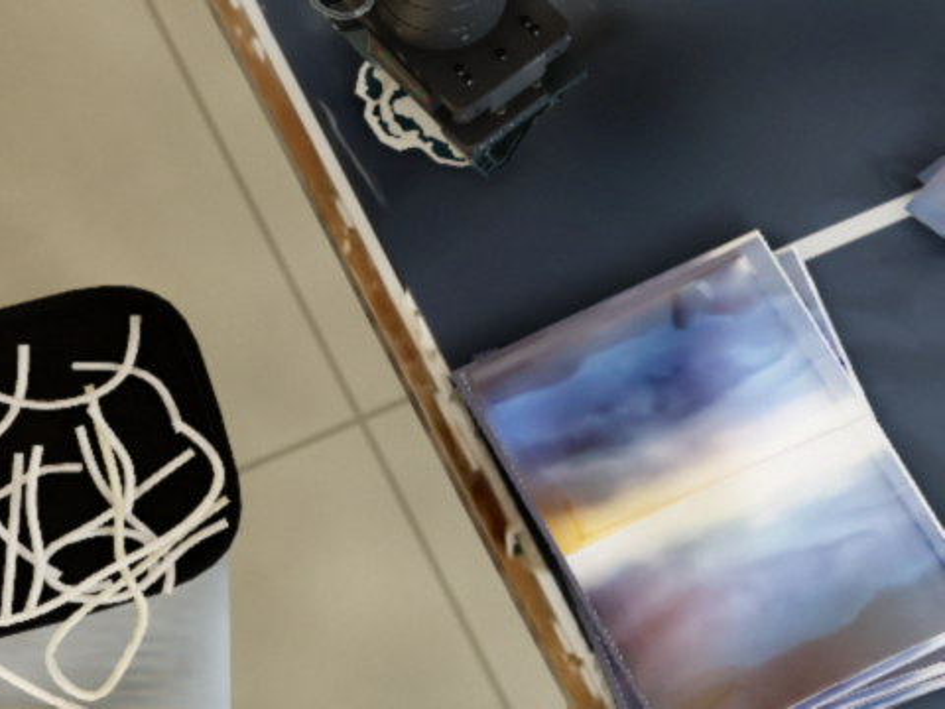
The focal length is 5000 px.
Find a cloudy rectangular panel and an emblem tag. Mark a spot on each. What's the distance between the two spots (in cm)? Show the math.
Cloudy rectangular panel: pixel (609, 438), depth: about 217.7 cm
Emblem tag: pixel (365, 85), depth: about 226.6 cm
Gap across the image: about 19.0 cm
Depth gap = 226.6 - 217.7 = 8.9 cm
Distance = sqrt(gap across the image^2 + depth gap^2) = sqrt(19.0^2 + 8.9^2) = 21.0 cm
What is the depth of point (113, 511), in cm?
245.6
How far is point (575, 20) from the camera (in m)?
2.285
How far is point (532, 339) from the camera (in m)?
2.201
